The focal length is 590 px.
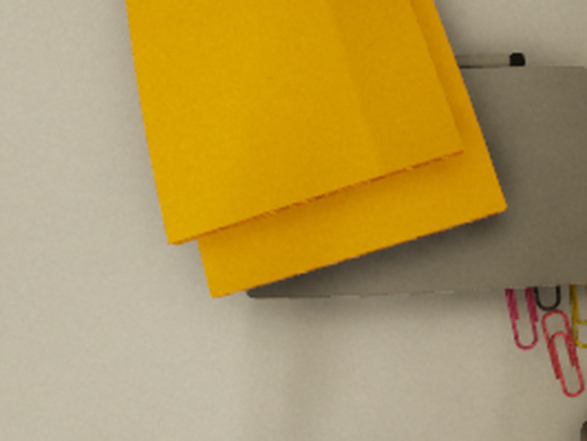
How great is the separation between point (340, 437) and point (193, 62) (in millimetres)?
115

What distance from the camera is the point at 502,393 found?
0.521ft

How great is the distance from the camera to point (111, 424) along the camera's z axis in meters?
0.183

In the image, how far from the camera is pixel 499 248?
0.143 m

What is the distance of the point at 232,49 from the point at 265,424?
0.356ft

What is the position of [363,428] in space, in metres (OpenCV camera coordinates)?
(0.019, 0.062, 0.167)

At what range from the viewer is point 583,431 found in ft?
0.487

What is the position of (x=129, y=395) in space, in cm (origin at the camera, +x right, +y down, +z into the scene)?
(-5.4, 5.6, 18.1)

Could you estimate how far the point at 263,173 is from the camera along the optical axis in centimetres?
14.3

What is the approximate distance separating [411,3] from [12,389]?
182mm

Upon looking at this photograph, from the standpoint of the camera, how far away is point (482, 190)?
0.447 ft

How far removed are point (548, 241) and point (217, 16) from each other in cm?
10.6

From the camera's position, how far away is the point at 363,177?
0.138 m

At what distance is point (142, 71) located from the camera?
0.155 meters

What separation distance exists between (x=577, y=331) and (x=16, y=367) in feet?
0.602

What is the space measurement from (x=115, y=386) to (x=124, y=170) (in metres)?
0.068

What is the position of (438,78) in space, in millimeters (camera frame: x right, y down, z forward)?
(35, -35, 138)

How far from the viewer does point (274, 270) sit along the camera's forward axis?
14.4 cm
